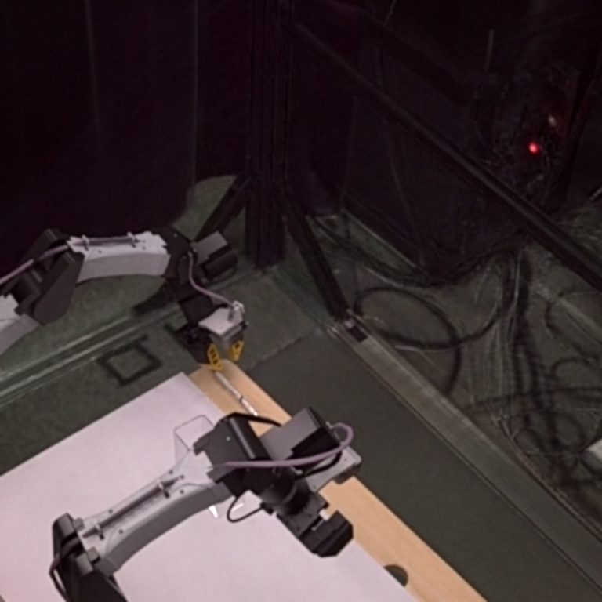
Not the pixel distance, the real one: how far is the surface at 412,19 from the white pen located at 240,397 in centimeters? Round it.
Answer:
~115 centimetres.
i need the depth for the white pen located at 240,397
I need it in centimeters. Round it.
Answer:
~246 centimetres.
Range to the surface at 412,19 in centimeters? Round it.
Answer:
~318 centimetres.
